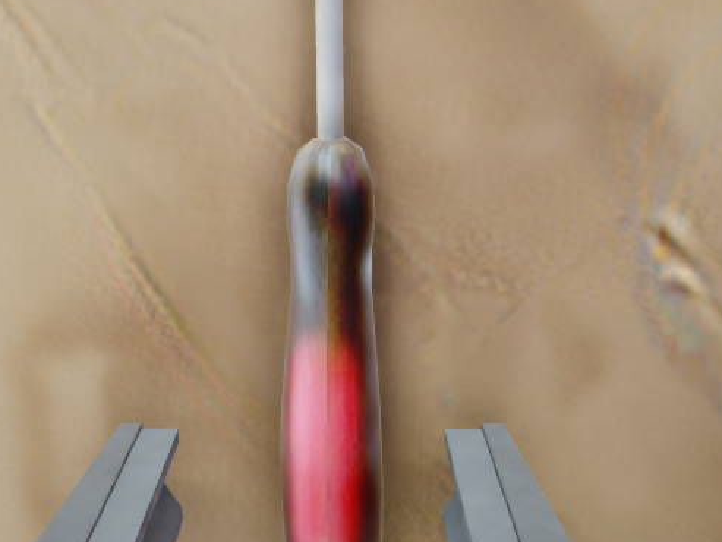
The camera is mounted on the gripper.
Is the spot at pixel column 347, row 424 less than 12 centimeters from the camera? nope
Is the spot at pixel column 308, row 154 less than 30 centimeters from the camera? yep
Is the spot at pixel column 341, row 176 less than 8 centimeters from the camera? nope
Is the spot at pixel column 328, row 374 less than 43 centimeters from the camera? yep
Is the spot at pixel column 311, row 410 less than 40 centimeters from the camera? yep
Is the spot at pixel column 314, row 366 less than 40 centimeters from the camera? yep
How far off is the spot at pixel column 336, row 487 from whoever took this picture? about 18.0 centimeters
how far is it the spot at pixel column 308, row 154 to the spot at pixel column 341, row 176 about 0.8 centimeters
